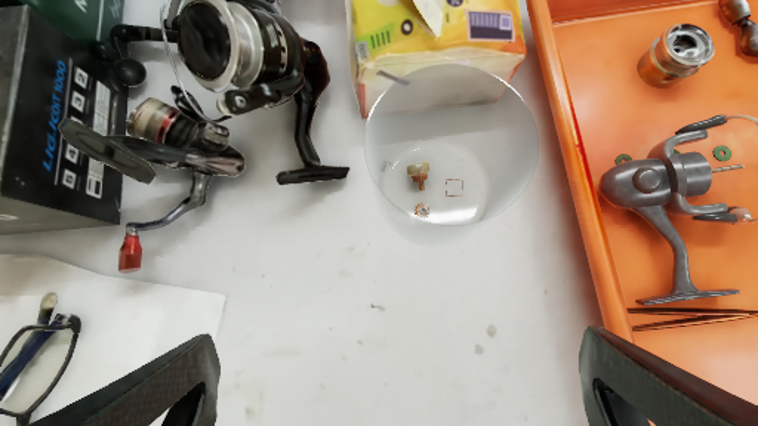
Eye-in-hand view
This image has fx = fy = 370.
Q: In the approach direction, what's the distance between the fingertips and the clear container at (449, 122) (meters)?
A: 0.170 meters.
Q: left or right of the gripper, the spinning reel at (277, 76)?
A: Left.
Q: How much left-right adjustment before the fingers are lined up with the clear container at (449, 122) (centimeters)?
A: Right by 3.8 centimeters.
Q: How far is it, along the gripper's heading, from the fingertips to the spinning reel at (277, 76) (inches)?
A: 6.7 inches.
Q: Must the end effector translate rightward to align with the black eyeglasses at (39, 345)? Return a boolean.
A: False
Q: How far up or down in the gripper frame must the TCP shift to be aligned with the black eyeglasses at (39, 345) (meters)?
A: Down by 0.102 meters.
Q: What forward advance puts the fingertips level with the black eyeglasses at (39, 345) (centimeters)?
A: 10.2 centimeters.
